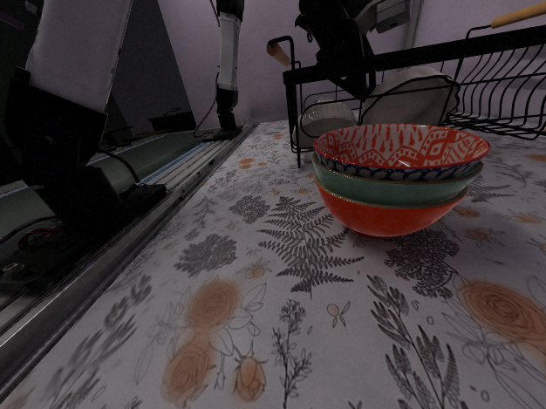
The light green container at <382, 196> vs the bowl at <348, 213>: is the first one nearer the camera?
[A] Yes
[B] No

A

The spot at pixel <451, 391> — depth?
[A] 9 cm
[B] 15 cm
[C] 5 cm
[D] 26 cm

A

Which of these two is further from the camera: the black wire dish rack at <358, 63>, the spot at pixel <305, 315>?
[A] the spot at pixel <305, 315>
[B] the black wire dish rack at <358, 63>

B

